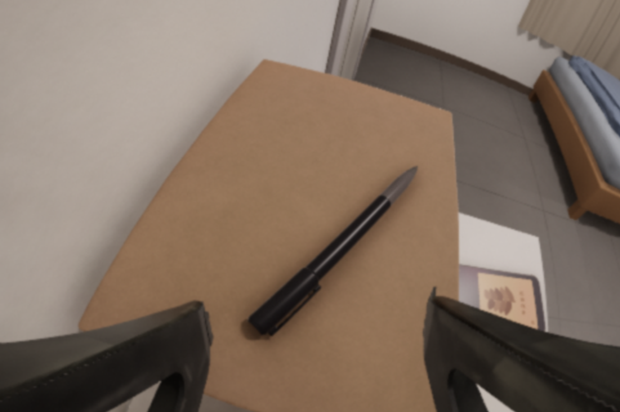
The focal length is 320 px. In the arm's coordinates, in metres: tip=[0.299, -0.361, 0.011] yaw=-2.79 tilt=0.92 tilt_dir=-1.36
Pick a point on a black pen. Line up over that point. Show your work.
Black pen: pixel (374, 213)
Spot straight below the gripper: (293, 362)
Offset right in the image ~ 0.040 m
Offset up in the image ~ 0.079 m
Image right, in the arm's axes = (cos(yaw), sin(yaw)) = (cos(-2.79), sin(-2.79)) = (-0.939, -0.344)
Image up, in the arm's axes = (-sin(yaw), cos(yaw)) = (0.344, -0.939)
Move = offset right * image right + offset up * image up = 0.040 * (-0.939, -0.344) + 0.079 * (0.344, -0.939) = (-0.010, -0.088) m
Goal = tip + move = (0.299, -0.361) + (-0.010, -0.088) = (0.289, -0.449) m
Length of the move = sqrt((-0.010)**2 + (-0.088)**2) = 0.089 m
Lined up before moving (within 0.02 m)? 0.089 >= 0.02, so no
